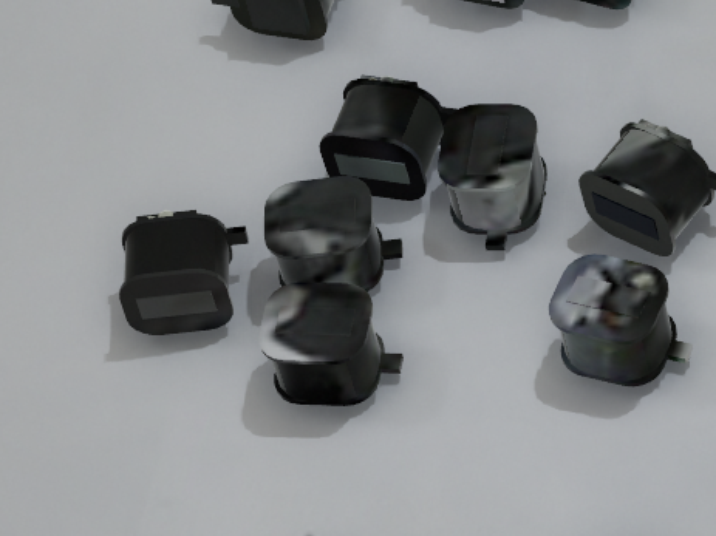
point [606, 286] observed depth	113 centimeters
point [161, 323] depth (from camera)	118 centimeters
point [350, 147] distance from lens	118 centimeters
